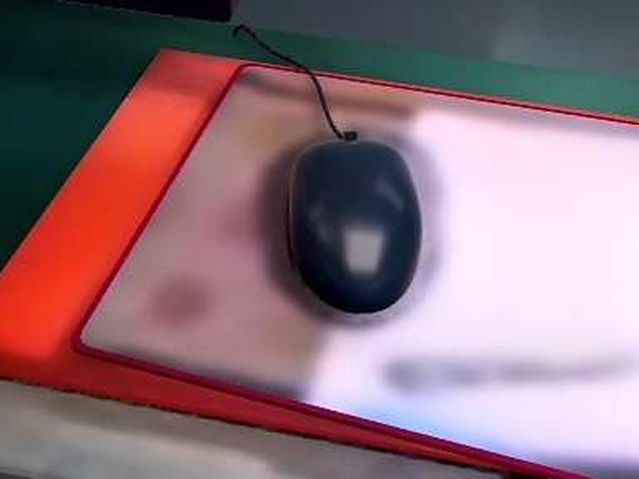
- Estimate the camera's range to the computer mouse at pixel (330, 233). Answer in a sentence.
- It's 51.3 cm away.
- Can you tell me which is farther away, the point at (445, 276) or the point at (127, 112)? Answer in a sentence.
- The point at (127, 112) is the farther one.
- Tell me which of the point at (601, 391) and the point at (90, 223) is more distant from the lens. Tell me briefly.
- The point at (90, 223), I'd say.
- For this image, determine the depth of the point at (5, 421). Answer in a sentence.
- Its depth is about 47.5 cm.
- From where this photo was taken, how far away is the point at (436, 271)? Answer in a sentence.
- I'd say 53.7 cm.
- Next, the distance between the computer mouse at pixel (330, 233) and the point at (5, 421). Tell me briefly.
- About 15.6 cm apart.
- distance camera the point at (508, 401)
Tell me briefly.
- Maybe 47.5 cm.
